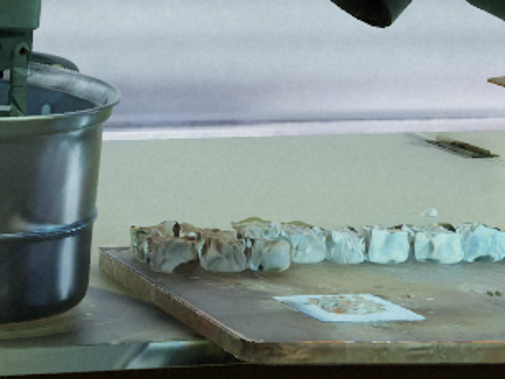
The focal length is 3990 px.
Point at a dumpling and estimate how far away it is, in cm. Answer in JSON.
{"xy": [443, 243], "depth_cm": 276.9}
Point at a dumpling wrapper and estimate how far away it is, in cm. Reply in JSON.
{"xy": [331, 308], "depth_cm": 258.2}
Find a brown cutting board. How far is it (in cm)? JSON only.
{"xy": [474, 312], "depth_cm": 261.7}
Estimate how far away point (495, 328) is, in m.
2.570
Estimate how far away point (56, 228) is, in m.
2.537
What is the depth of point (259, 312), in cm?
257.2
